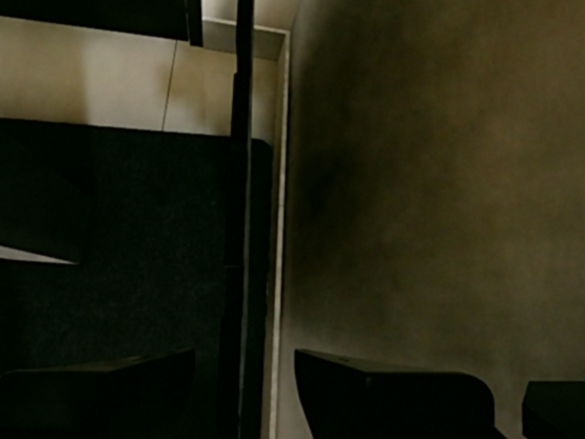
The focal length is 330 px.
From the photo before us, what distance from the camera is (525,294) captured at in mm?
158

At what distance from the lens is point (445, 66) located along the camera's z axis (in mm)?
217

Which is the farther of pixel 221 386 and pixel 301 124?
pixel 301 124

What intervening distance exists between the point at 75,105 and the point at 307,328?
741mm

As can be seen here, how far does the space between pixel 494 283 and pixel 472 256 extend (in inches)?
0.72

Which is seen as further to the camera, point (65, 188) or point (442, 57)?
point (65, 188)

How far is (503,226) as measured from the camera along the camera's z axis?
0.558 feet

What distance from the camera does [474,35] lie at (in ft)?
0.635

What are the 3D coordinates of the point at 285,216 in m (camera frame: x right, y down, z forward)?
(-0.019, -0.008, 0.676)

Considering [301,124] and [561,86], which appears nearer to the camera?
[561,86]

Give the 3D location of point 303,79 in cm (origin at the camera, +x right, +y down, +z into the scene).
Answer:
(1.7, -26.6, 61.4)

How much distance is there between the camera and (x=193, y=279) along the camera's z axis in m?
0.712

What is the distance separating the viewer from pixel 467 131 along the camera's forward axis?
19.5cm

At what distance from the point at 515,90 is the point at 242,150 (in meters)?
0.132

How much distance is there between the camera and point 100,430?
0.240 feet

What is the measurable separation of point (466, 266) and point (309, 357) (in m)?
0.114

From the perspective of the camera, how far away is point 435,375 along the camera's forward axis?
0.082 m
